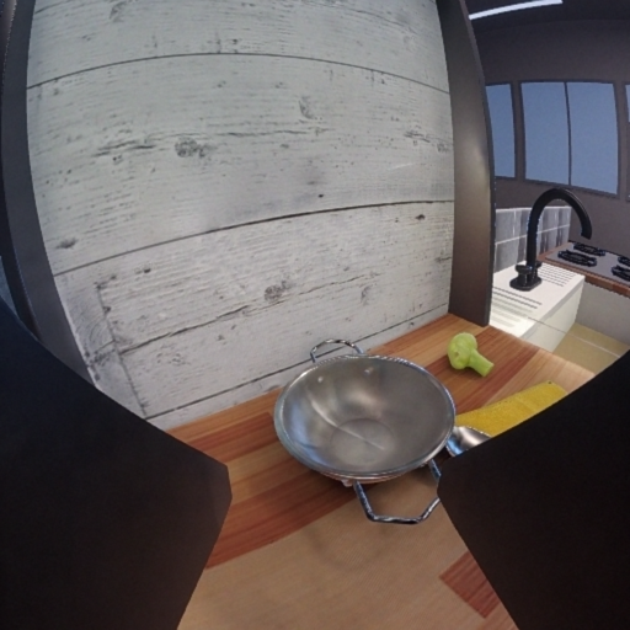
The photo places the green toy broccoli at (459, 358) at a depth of 208mm.
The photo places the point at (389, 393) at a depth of 193mm.
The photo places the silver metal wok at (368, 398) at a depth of 197mm.
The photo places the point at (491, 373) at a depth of 212mm.
